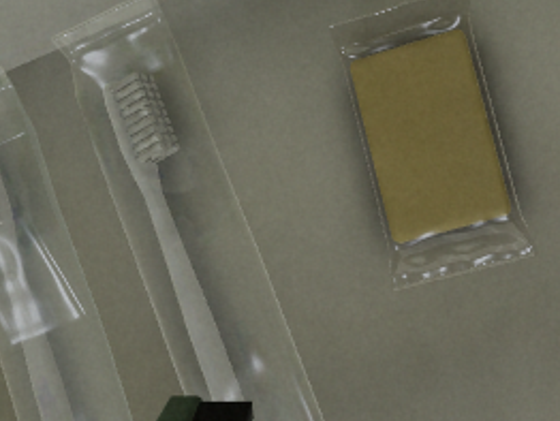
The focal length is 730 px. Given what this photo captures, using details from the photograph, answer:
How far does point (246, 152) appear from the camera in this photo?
223 mm

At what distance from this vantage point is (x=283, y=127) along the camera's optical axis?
0.219 metres

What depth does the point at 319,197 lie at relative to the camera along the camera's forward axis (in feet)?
0.702

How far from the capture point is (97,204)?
0.239 metres

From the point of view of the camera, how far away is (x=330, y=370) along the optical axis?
0.211 m

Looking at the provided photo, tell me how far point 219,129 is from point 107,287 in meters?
0.060

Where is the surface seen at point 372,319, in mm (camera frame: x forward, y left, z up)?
(207, -27, -31)

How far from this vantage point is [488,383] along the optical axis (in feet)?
0.638

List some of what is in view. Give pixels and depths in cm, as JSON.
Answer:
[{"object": "beige soap packet", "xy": [454, 167], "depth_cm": 19.1}]

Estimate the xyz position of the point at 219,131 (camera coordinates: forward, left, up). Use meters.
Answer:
(0.226, 0.017, 0.024)

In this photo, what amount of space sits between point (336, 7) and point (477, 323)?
0.101 meters

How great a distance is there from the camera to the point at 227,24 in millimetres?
226

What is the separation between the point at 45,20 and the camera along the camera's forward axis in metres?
0.226
